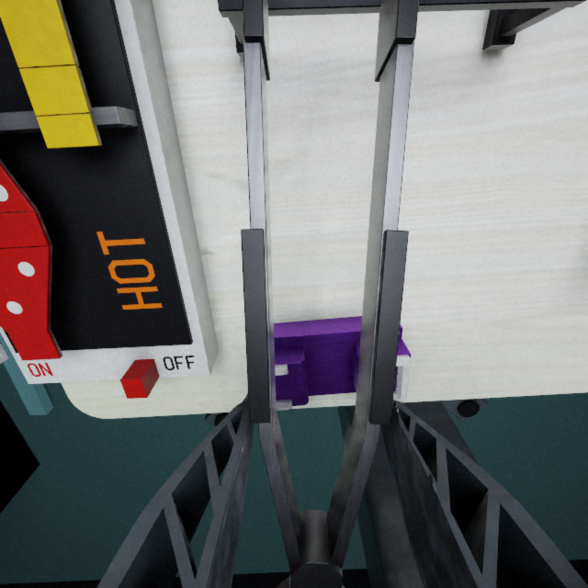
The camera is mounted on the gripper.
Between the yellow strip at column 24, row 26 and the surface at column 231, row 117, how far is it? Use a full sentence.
As the crow flies, the surface at column 231, row 117 to the yellow strip at column 24, row 26 is 0.078 m.
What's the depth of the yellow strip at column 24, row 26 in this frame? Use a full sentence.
From the viewpoint of this photo, the yellow strip at column 24, row 26 is 0.102 m away.
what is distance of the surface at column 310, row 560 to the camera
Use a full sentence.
In camera coordinates, the surface at column 310, row 560 has a depth of 0.087 m.
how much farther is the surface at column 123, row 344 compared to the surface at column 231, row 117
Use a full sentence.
Along the optical axis, the surface at column 123, row 344 is offset behind the surface at column 231, row 117 by 0.023 m.
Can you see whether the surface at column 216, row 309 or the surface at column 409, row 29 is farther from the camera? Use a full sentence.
Checking the surface at column 216, row 309 against the surface at column 409, row 29, the farther from the camera turns out to be the surface at column 216, row 309.
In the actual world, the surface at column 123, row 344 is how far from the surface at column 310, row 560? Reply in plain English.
Straight-line distance, the surface at column 123, row 344 to the surface at column 310, row 560: 0.146 m.
